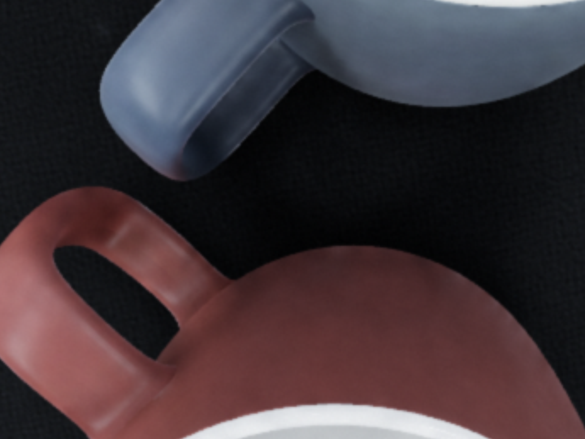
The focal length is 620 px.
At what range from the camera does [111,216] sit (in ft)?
0.440

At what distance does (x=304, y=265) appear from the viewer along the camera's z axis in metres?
0.118

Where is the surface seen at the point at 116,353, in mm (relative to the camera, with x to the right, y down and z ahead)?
(-24, 19, 91)

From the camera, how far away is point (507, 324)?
0.108m

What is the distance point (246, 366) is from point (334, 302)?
0.064 feet

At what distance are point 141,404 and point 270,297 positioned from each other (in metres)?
0.026

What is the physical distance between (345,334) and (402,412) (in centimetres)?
1.8

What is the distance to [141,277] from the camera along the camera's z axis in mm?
142

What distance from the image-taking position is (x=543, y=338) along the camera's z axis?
152 mm

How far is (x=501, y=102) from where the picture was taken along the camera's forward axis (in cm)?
14.6

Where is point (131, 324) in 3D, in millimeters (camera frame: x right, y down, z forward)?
(-40, 27, 166)

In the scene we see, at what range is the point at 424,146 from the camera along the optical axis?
0.492 ft

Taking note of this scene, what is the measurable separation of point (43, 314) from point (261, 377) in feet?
0.111

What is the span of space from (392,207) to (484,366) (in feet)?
0.242

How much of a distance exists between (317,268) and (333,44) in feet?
0.135

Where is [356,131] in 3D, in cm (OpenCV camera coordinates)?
(1.7, -2.2, 15.2)

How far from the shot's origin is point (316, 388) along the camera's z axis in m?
0.073

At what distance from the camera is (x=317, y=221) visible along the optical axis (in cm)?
15.6
